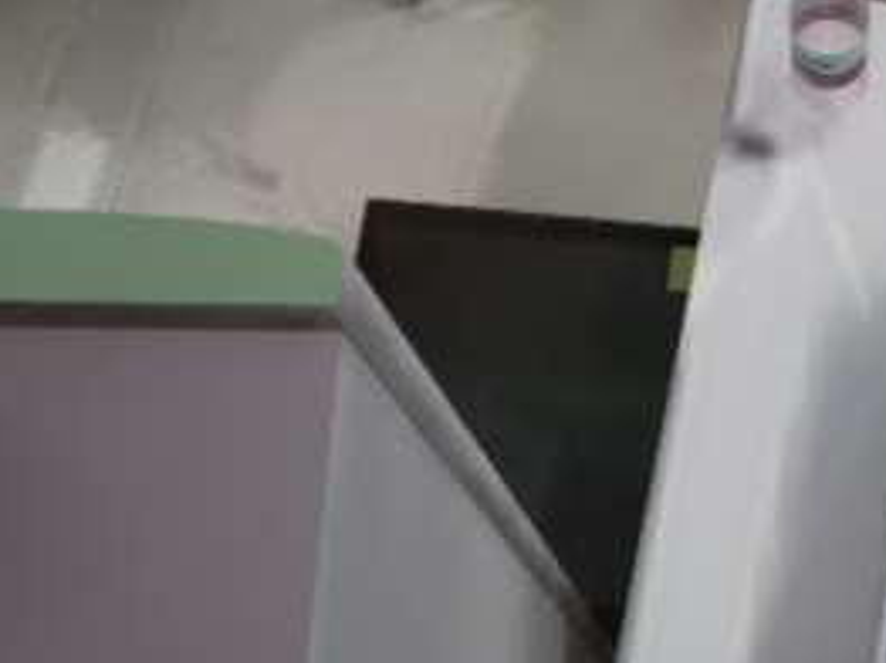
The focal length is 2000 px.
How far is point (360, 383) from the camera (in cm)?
101.1
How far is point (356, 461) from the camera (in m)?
1.005
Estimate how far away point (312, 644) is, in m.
0.922
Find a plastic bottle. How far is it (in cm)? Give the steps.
Location: (816, 28)
Endpoints: (792, 28), (868, 28)
Apparent size = 868 − 792 = 76 px
Physical size ≈ 6.3 cm
Distance from the camera = focal length × physical size / apparent size = 2000 × 6.3 / 76 = 165.8 cm
